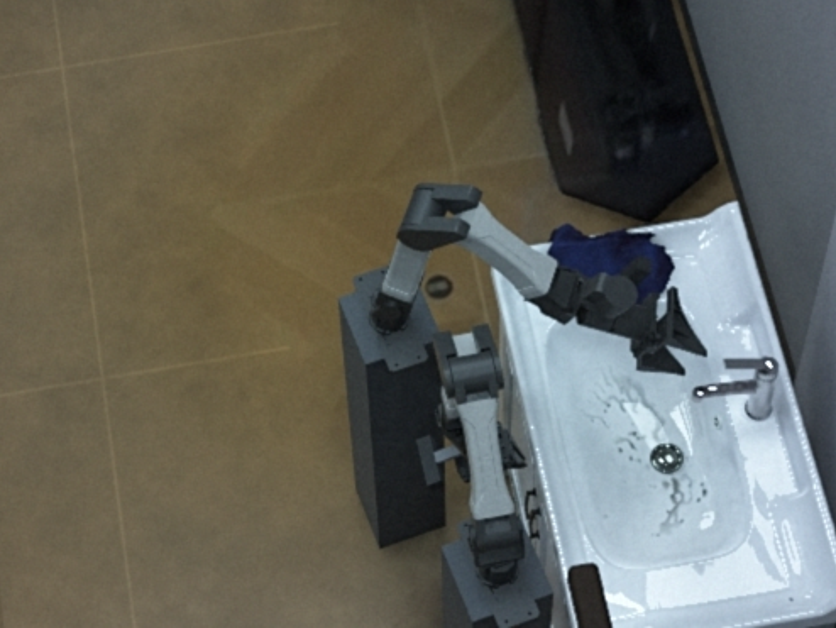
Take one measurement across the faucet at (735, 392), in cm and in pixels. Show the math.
True size ≈ 13.6 cm
Edges: (695, 387), (773, 398)
Size in pixels = √((773 - 695)² + (398 - 387)²) = 79 px
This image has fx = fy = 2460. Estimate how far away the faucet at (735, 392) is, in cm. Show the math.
Depth = focal length × true size / size in pixels = 2460 × 13.6 / 79 = 423.5 cm
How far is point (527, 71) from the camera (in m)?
5.412
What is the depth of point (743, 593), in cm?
397.0
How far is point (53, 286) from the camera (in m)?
5.185
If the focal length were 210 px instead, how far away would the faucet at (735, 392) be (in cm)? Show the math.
Depth = focal length × true size / size in pixels = 210 × 13.6 / 79 = 36.2 cm
